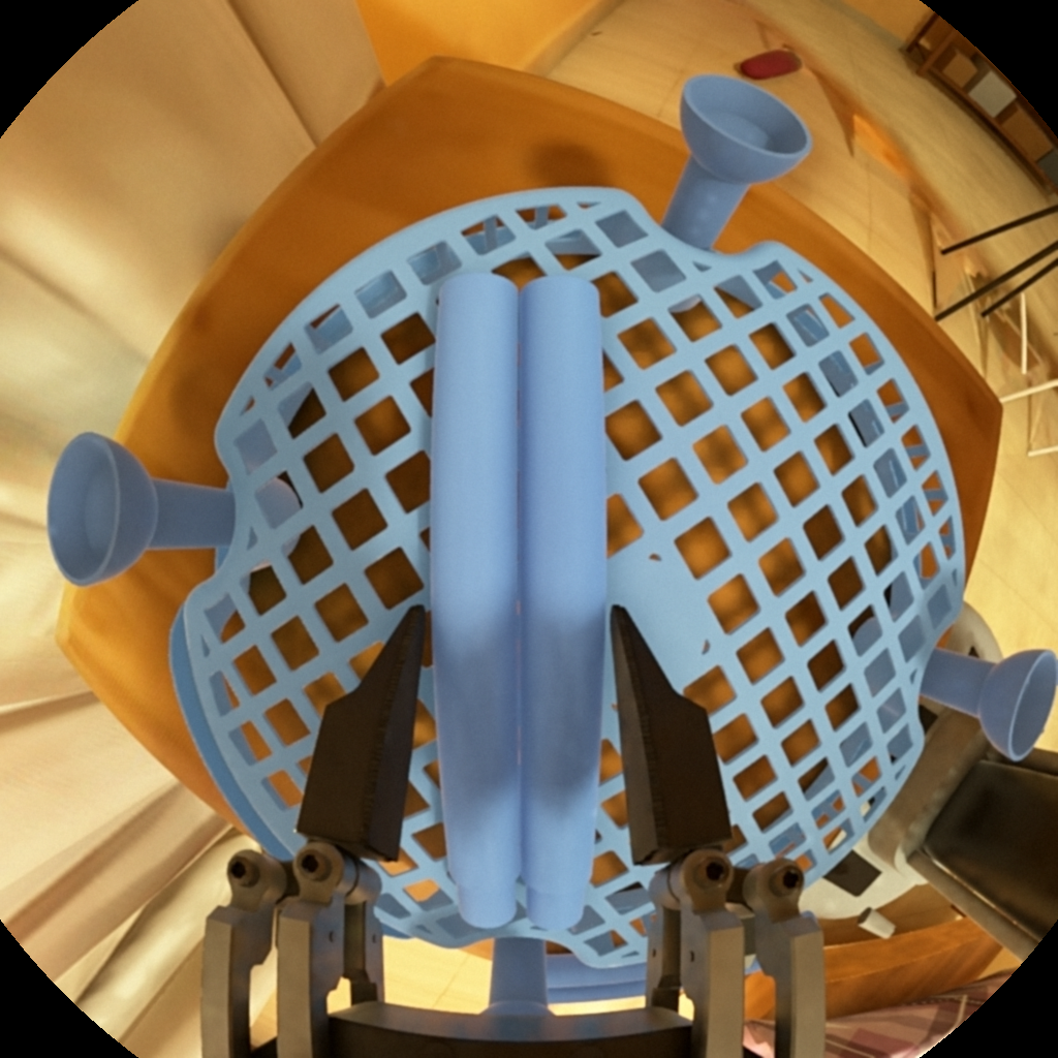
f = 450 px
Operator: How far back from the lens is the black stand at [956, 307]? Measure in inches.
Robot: I'd say 24.8 in.
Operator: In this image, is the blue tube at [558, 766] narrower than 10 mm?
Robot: no
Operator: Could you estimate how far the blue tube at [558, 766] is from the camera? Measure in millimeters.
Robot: It's 98 mm away.
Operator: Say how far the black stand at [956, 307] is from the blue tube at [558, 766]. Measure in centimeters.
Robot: About 126.6 cm apart.
